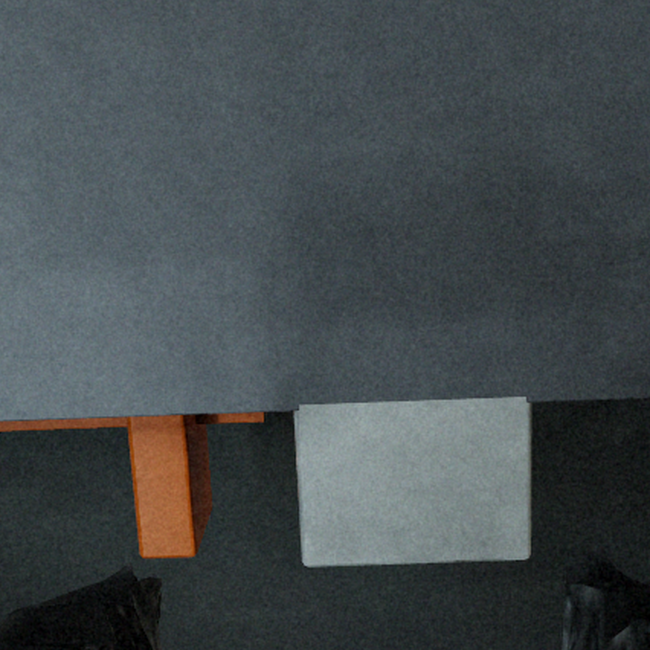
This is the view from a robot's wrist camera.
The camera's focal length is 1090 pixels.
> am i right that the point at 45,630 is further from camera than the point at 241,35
no
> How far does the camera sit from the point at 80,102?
The camera is 15.5 centimeters from the point at 80,102.
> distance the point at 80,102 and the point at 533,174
They're about 6.5 centimeters apart.
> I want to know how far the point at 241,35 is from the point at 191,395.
approx 5.2 centimeters
